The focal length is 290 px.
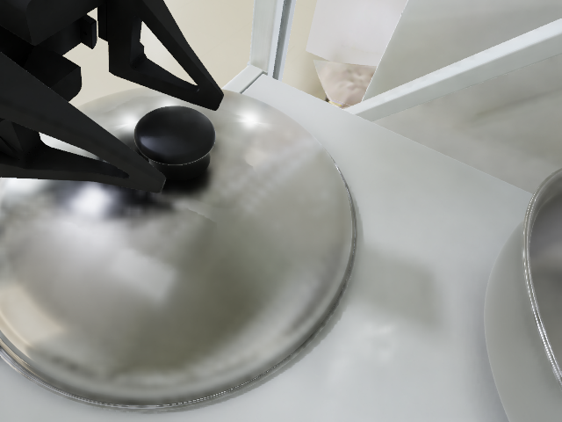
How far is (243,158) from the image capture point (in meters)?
0.183

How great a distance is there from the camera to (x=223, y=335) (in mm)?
142

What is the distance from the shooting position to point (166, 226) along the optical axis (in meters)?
0.151

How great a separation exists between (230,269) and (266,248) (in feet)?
0.075

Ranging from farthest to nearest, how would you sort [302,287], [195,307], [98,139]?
[302,287] → [195,307] → [98,139]

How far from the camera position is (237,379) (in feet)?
0.487

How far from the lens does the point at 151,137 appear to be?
0.146 m

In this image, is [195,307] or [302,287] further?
[302,287]

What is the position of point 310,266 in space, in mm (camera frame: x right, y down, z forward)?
(17, 32, 169)

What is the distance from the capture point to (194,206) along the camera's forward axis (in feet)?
0.519

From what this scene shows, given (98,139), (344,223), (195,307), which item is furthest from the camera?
(344,223)

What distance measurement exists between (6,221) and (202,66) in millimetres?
134

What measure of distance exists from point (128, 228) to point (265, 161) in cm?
8.8

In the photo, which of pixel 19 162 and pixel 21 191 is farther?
pixel 21 191

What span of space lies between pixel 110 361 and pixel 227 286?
6.1 centimetres

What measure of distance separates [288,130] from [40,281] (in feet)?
0.574

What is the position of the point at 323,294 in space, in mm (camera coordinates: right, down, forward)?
(25, 48, 169)

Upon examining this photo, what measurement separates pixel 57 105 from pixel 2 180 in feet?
0.325

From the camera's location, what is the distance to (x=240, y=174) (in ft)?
0.576

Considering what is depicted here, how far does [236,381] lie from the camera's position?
0.148 meters

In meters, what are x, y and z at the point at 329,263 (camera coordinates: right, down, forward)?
(0.029, 0.031, 0.176)

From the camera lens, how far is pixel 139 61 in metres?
0.190

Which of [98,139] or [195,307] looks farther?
[195,307]
